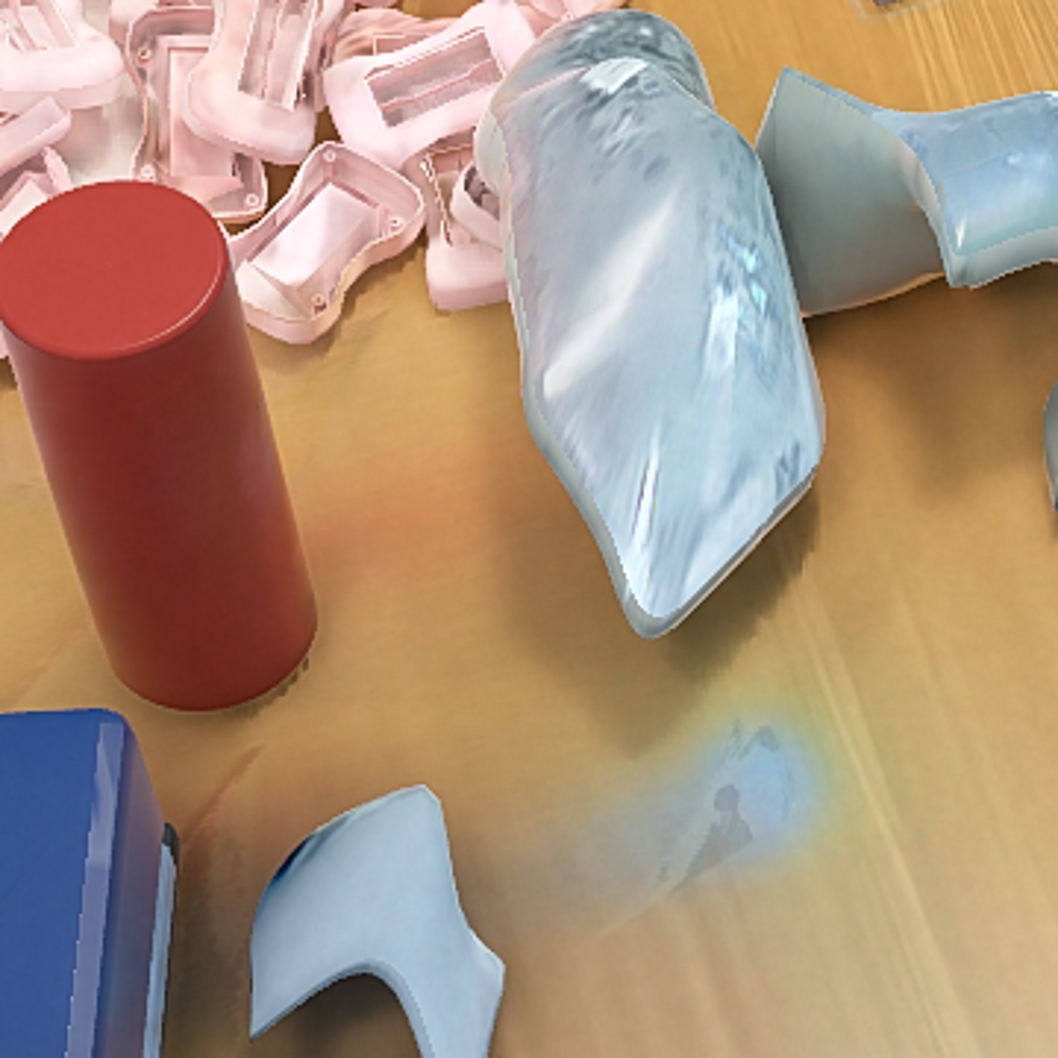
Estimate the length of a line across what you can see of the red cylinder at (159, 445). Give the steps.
Actual span ≈ 7.7 cm
Endpoints: (44, 475), (269, 418)
Apparent span = √((269 − 44)² + (475 − 418)²) = 232 px
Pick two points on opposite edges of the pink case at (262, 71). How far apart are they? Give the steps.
Actual span ≈ 4.4 cm
Endpoints: (203, 59), (314, 83)
Apparent span = √((314 − 203)² + (83 − 59)²) = 114 px
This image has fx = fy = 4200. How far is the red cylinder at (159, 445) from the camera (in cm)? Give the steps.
Distance from the camera = focal length × actual span ÷ apparent span = 4200 × 7.7 ÷ 232 = 139.4 cm
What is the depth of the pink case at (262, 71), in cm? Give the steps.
Distance from the camera = focal length × actual span ÷ apparent span = 4200 × 4.4 ÷ 114 = 162.1 cm
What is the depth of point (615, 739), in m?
1.484
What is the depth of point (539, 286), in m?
1.485
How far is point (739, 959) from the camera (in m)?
1.427
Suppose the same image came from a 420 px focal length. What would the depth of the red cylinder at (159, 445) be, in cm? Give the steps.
Distance from the camera = focal length × actual span ÷ apparent span = 420 × 7.7 ÷ 232 = 13.9 cm
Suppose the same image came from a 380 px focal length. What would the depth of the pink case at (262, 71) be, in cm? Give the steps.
Distance from the camera = focal length × actual span ÷ apparent span = 380 × 4.4 ÷ 114 = 14.7 cm
